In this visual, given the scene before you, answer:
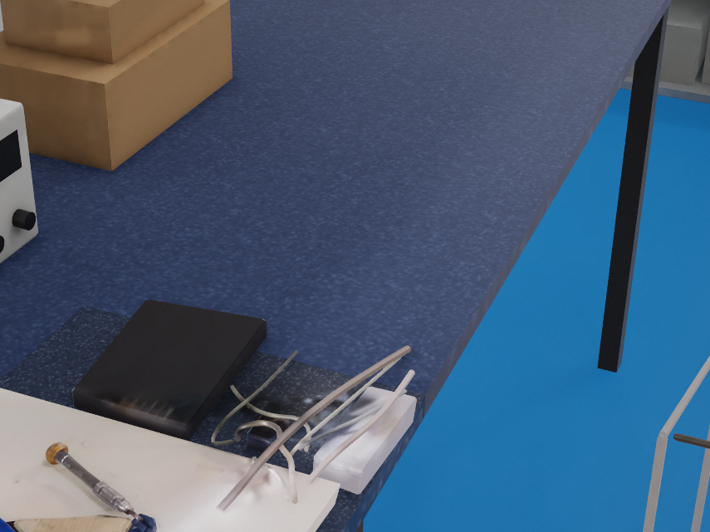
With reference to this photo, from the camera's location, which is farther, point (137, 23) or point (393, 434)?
point (137, 23)

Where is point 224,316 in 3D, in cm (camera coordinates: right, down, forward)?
(-12.4, 4.8, 134.8)

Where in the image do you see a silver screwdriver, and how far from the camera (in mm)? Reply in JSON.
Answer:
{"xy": [114, 500], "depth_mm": 1079}

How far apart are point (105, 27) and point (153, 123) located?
14.3 centimetres

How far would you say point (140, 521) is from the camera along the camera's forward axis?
1069 millimetres

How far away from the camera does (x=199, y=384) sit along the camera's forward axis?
1.25 m

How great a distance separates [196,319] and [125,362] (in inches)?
3.62

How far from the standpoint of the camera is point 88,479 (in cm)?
109.9

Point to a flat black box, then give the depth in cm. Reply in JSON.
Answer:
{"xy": [130, 387], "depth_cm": 125.0}

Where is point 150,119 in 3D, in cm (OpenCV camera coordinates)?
(-24.5, -17.5, 170.5)

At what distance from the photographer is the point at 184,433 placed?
1203 millimetres

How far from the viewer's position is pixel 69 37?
1.65m

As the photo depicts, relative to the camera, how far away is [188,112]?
5.871ft

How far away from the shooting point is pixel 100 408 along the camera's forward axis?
4.060 feet

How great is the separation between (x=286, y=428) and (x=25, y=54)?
675mm

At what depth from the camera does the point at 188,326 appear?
1.33 metres

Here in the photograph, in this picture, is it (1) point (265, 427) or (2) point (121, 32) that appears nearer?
(1) point (265, 427)

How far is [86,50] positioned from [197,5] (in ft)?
0.67

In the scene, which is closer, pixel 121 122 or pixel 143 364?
pixel 143 364
